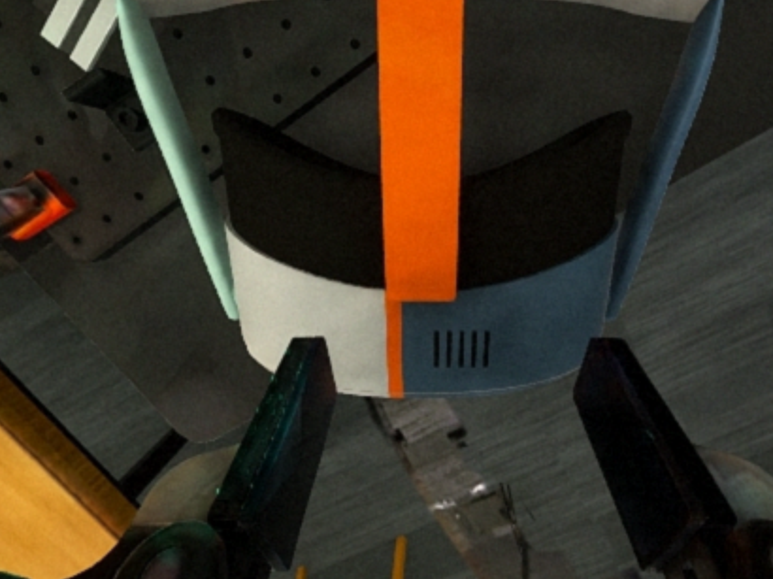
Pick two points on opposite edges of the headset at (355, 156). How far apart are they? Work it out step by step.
True size ≈ 19.1 cm
Opposite edges: (164, 156), (678, 156)
Size in the image = 678 − 164 = 514 px
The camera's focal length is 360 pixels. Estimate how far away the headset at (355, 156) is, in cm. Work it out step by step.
Distance from the camera = focal length × true size / size in the image = 360 × 19.1 / 514 = 13.4 cm
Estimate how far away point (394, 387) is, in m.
0.151
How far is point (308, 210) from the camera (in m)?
0.133
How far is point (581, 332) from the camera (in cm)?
15.2
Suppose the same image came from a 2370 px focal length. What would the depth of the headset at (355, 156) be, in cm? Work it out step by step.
Distance from the camera = focal length × true size / size in the image = 2370 × 19.1 / 514 = 88.1 cm
